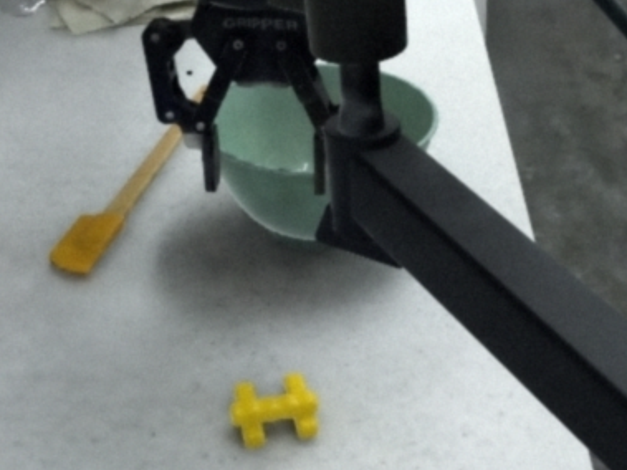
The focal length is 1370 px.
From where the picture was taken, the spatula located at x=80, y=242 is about 38 in away.
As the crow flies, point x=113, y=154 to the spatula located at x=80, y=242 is 6 in.
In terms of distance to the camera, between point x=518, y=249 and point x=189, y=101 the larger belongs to point x=189, y=101.
